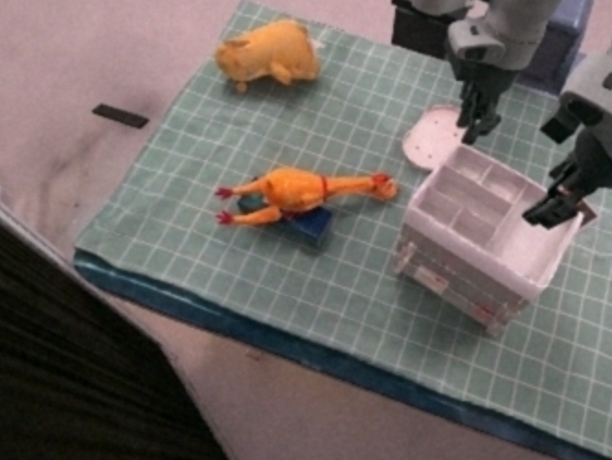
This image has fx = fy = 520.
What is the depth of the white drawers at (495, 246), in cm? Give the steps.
True size ≈ 21.4 cm
Opposite edges: (413, 193), (549, 282)
Size in pixels = √((549 - 413)² + (282 - 193)²) = 163 px
Distance = focal length · true size / size in pixels = 520 · 21.4 / 163 = 68.3 cm
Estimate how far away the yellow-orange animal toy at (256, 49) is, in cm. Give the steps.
True size ≈ 18.2 cm
Opposite edges: (219, 47), (313, 54)
Size in pixels = √((313 - 219)² + (54 - 47)²) = 94 px
Distance = focal length · true size / size in pixels = 520 · 18.2 / 94 = 100.7 cm
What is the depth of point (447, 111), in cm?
108.2
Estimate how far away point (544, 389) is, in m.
0.858
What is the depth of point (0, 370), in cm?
46.5
